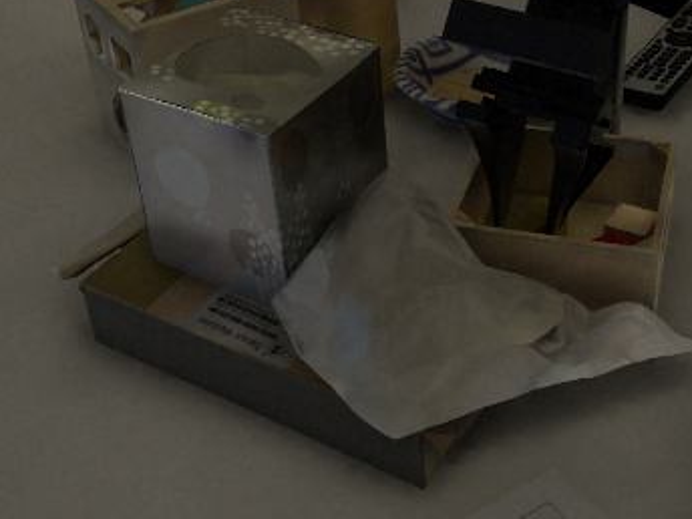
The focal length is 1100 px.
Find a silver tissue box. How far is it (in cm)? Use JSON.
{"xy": [260, 139], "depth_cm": 58.1}
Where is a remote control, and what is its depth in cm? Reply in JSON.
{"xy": [650, 79], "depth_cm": 91.8}
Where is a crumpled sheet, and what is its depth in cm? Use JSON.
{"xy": [387, 338], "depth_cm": 61.2}
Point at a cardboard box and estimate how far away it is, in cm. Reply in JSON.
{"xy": [224, 347], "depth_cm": 63.3}
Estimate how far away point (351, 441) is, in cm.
60.5
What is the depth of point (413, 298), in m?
0.62
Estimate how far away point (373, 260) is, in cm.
64.6
